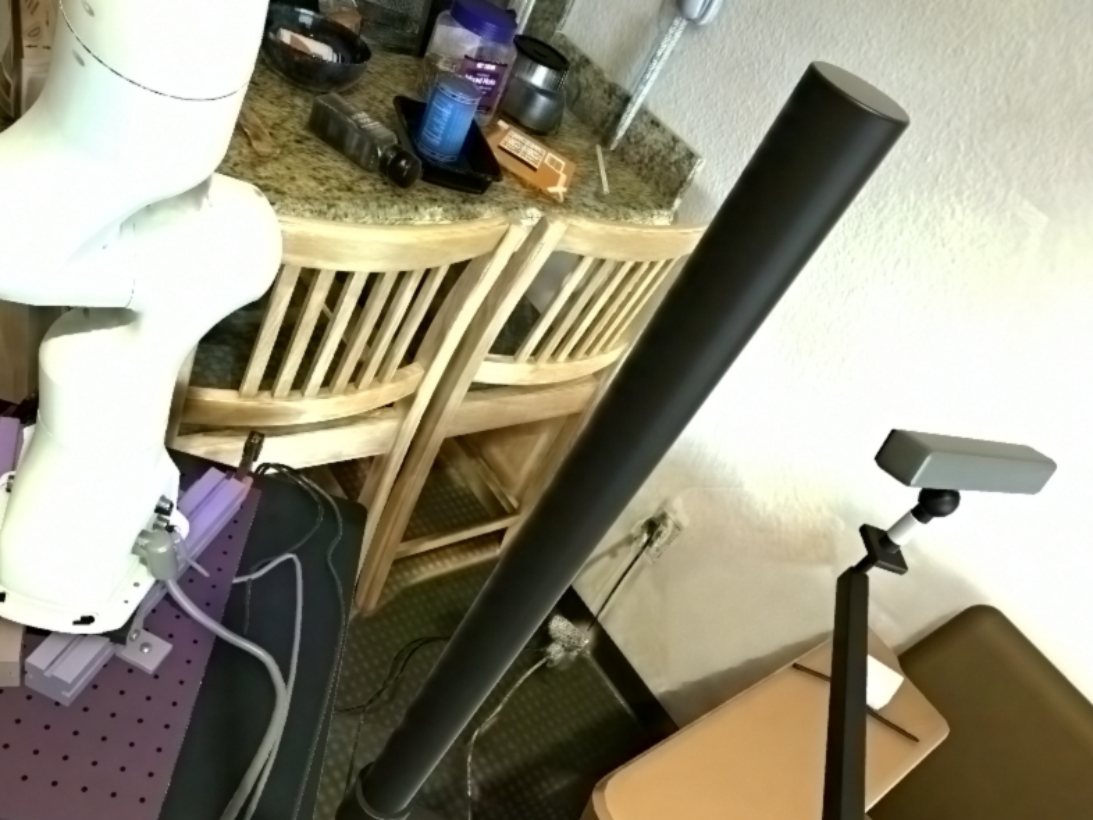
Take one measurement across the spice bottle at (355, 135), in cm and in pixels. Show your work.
True span ≈ 12.9 cm
Opposite edges: (311, 104), (382, 153)
Span in the image = √((382 - 311)² + (153 - 104)²) = 86 px
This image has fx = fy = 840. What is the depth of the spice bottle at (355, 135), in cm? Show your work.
Depth = focal length × true span / span in the image = 840 × 12.9 / 86 = 126.0 cm
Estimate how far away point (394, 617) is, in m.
1.945
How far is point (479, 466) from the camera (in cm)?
219.2
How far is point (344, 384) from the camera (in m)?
1.265
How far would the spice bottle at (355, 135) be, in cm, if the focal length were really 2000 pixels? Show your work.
Depth = focal length × true span / span in the image = 2000 × 12.9 / 86 = 300.0 cm
